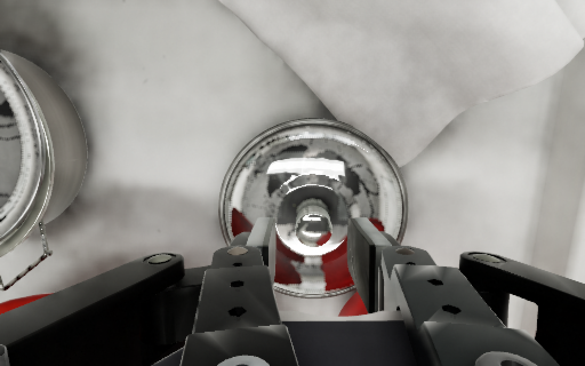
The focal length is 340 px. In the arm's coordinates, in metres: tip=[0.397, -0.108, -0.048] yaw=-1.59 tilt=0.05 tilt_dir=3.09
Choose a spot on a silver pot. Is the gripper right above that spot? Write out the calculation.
Silver pot: pixel (45, 88)
Going straight down, the gripper lands at: (310, 229)
Gap right in the picture ≈ -0.115 m
Gap up in the picture ≈ 0.061 m
Picture right, in the arm's axes = (cos(yaw), sin(yaw)) = (cos(-1.59), sin(-1.59)) = (-0.019, -1.000)
Picture up, in the arm's axes = (-sin(yaw), cos(yaw)) = (1.000, -0.019)
Move = gap right × picture right + gap up × picture up = -0.115 × (-0.019, -1.000) + 0.061 × (1.000, -0.019) = (0.063, 0.114) m
Goal = tip + move = (0.397, -0.108) + (0.063, 0.114) = (0.460, 0.006) m
Length of the move = √(0.063² + 0.114²) = 0.130 m
Lined up (within 0.02 m)? 0.130 ≥ 0.02, so no
